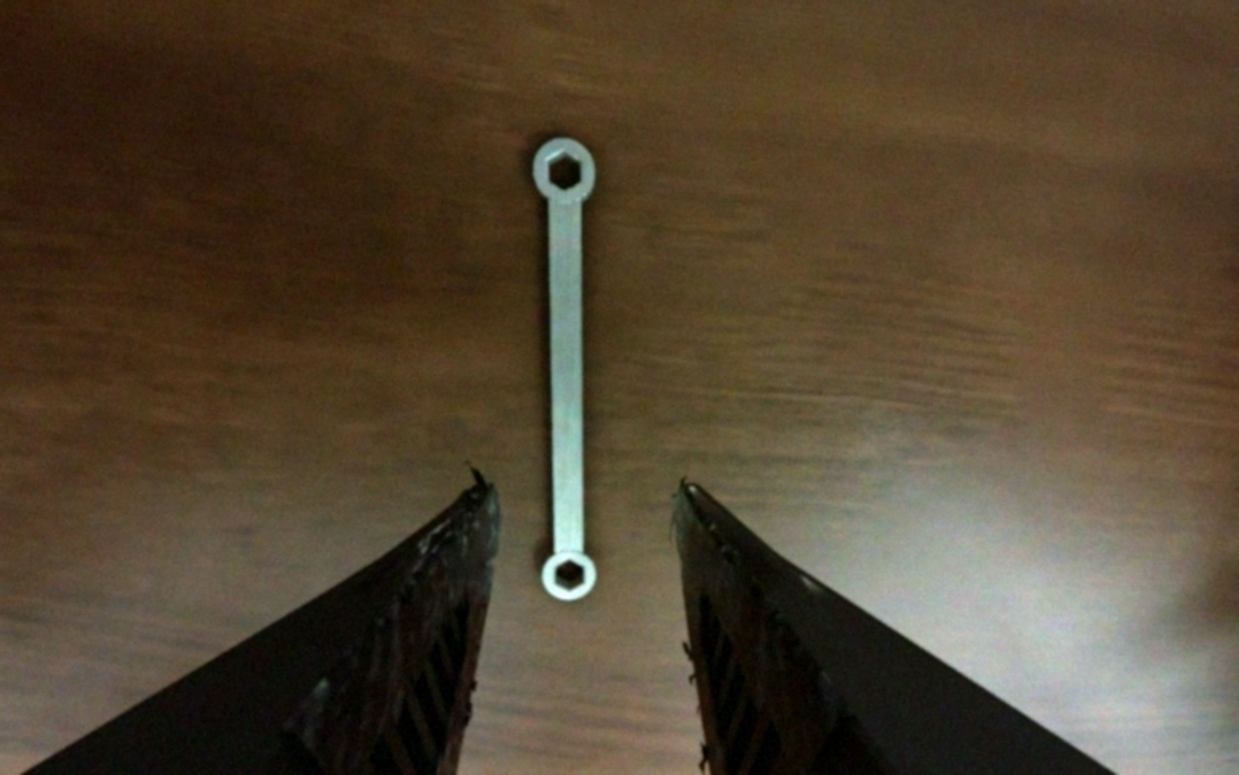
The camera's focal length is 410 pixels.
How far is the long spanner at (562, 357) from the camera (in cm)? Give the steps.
Actual size ≈ 17.2 cm
Edges: (562, 139), (564, 598)
Size in the image = √((564 − 562)² + (598 − 139)²) = 459 px
Distance = focal length × actual size ÷ size in the image = 410 × 17.2 ÷ 459 = 15.4 cm
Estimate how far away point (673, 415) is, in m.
0.16
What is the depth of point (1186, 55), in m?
0.15
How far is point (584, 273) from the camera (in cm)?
15.3
